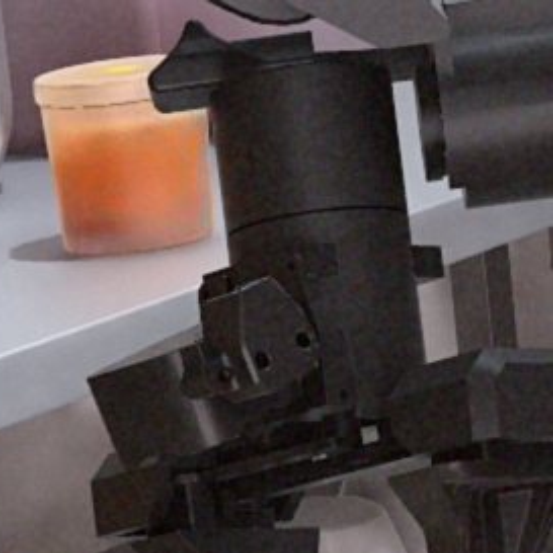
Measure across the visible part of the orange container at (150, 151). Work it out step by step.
Real size: about 9.4 cm
Opposite edges: (50, 171), (208, 140)
Size in the image = sqrt((208 - 50)^2 + (171 - 140)^2) = 161 px
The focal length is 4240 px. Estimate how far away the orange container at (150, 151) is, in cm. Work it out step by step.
Depth = focal length * real size / size in the image = 4240 * 9.4 / 161 = 247.6 cm
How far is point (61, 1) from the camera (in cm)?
284.2
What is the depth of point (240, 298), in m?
1.244
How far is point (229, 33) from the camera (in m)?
2.859
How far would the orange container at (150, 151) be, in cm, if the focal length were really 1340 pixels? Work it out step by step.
Depth = focal length * real size / size in the image = 1340 * 9.4 / 161 = 78.2 cm
